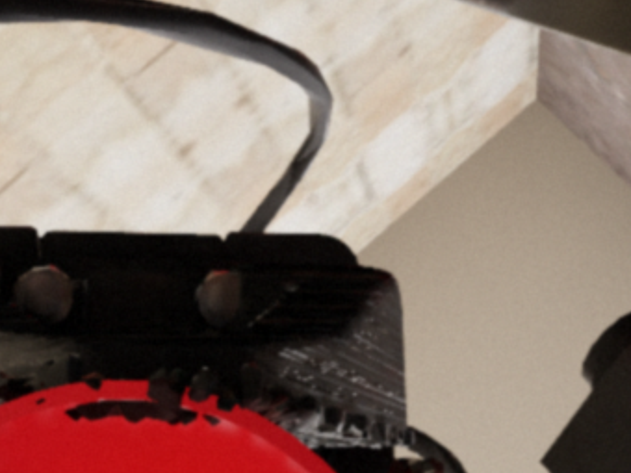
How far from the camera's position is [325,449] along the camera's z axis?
16.9 centimetres

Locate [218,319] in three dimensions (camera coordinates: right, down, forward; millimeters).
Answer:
(-12, 10, 159)

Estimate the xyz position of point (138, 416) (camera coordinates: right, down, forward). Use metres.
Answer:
(-0.012, 0.013, 0.093)

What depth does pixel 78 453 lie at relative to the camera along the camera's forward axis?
103mm

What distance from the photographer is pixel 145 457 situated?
10.5 centimetres

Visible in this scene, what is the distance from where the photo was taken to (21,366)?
0.100m

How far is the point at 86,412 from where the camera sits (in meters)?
0.093

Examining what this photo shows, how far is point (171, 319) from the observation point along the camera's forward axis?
0.525ft

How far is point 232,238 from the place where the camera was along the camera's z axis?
0.186 metres

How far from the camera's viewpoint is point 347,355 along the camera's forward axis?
13.0 centimetres

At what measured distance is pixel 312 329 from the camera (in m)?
0.130
